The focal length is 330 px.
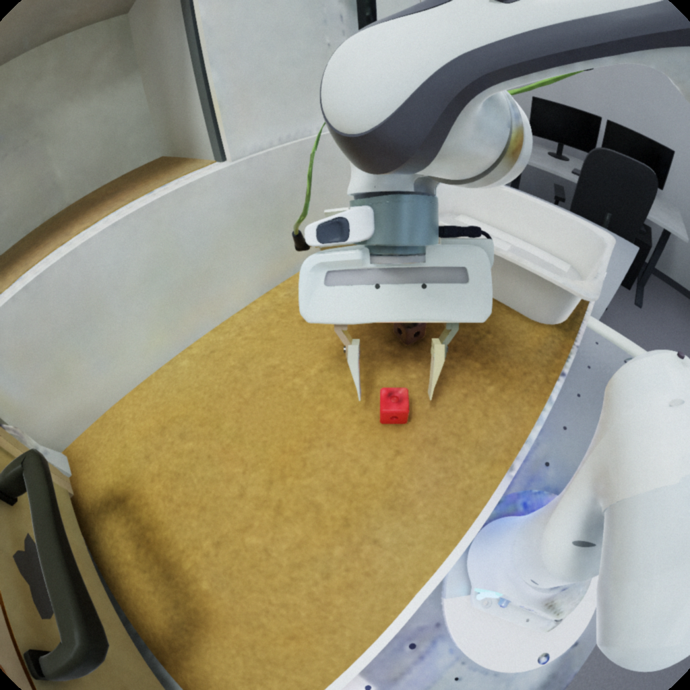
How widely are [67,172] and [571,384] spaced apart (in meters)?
1.17

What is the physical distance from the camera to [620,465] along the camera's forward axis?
0.15 metres

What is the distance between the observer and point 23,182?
1.176ft

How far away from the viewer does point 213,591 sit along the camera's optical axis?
0.26m

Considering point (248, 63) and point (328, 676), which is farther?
point (248, 63)

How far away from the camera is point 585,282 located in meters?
0.37

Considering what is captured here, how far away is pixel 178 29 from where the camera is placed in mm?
263

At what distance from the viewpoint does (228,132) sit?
1.176 feet

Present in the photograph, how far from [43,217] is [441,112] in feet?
2.47

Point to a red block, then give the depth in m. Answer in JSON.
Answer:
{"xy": [397, 408], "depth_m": 0.359}

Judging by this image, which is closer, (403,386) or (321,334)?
(403,386)

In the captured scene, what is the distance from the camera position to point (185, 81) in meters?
0.33

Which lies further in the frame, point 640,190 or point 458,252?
point 640,190

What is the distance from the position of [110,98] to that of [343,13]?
48.3cm

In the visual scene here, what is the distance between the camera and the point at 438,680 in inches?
11.07

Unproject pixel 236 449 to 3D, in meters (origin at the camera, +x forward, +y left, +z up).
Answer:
(0.374, 0.134, -0.129)

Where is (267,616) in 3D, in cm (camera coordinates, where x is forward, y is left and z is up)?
(24.2, 7.9, -27.5)

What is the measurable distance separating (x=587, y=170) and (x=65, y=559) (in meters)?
2.11
